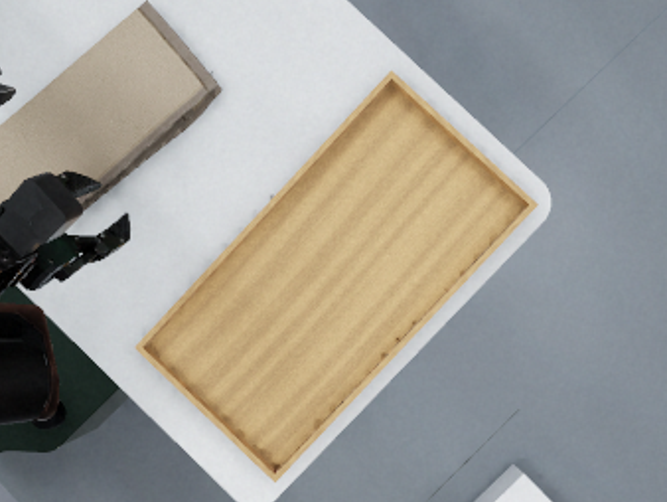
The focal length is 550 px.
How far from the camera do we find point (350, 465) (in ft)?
4.849

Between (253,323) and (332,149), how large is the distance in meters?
0.257

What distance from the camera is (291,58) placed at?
782mm

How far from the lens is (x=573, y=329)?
151.0 centimetres

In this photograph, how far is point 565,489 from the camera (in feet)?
4.792

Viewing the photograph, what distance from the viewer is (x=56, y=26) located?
0.794m

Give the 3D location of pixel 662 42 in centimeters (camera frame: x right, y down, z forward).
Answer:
(89.6, -56.1, 159.5)

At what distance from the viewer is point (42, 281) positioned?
581mm

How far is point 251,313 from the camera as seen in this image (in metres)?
0.739

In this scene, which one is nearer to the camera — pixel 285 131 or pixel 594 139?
pixel 285 131

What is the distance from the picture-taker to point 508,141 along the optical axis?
1.573m

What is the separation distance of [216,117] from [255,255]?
7.84 inches

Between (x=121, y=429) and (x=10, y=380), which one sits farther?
(x=121, y=429)

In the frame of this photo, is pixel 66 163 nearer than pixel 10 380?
No

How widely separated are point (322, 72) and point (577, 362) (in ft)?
3.715

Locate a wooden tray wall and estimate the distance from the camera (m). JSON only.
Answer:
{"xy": [484, 163], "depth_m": 0.736}

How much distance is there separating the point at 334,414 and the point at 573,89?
127.5 centimetres

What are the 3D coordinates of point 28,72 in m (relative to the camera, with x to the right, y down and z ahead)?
(-0.427, -0.246, 0.789)
